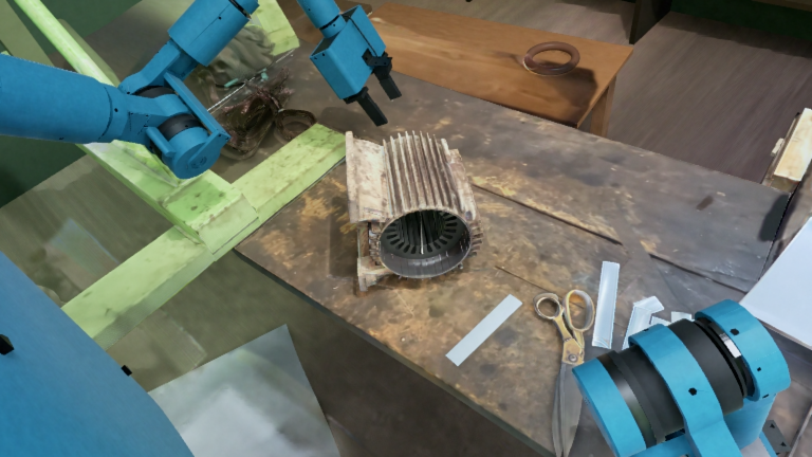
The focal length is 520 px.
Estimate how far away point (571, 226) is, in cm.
83.1
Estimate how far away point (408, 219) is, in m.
0.82
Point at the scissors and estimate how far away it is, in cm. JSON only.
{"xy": [571, 350], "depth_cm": 68.1}
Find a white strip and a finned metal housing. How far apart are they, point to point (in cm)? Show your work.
White strip: at (608, 311), depth ≈ 72.0 cm
Finned metal housing: at (374, 183), depth ≈ 72.8 cm
Gap across the image ≈ 37.0 cm
Depth gap = 72.8 − 72.0 = 0.8 cm
Distance = √(gap across the image² + depth gap²) = √(37.0² + 0.8²) = 37.0 cm
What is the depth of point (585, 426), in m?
0.63
